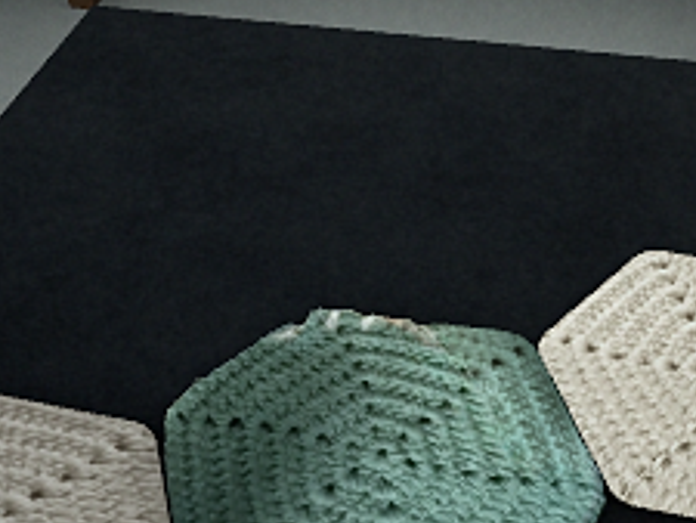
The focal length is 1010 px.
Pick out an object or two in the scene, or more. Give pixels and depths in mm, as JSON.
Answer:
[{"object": "green crocheted hexagon", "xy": [378, 475], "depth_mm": 387}]

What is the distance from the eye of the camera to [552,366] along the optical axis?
42.7 cm

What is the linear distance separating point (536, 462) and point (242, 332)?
144 millimetres

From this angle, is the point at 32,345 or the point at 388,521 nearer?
the point at 388,521

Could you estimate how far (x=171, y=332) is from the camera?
455 mm

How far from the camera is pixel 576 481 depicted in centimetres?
38.2

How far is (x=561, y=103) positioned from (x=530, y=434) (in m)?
0.247

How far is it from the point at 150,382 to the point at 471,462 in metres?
0.141

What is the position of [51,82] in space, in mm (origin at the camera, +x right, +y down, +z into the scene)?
(-164, -98, 600)

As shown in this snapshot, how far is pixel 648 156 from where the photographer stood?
0.543 m

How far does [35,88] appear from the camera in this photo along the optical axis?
0.596 meters

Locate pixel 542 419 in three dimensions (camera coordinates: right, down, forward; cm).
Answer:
(8.0, 6.5, 40.5)

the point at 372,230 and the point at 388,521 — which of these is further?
the point at 372,230

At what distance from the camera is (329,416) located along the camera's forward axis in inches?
16.14

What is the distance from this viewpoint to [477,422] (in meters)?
0.405

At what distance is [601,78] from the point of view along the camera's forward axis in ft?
1.965

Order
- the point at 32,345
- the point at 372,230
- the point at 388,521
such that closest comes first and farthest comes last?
the point at 388,521 < the point at 32,345 < the point at 372,230

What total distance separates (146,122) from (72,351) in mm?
167
